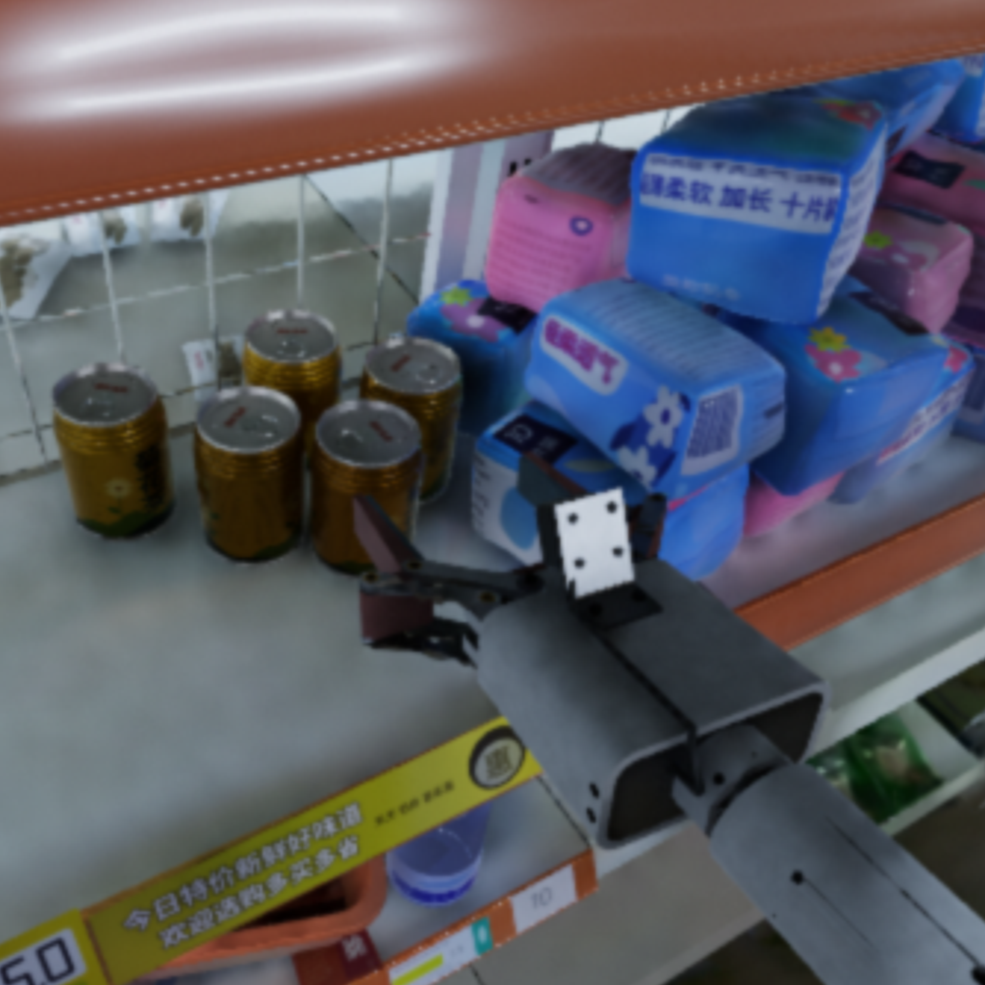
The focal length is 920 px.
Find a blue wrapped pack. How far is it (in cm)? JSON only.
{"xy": [691, 432], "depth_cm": 46.4}
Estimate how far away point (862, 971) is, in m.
0.23
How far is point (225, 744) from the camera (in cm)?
47.3
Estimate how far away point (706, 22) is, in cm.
20.7
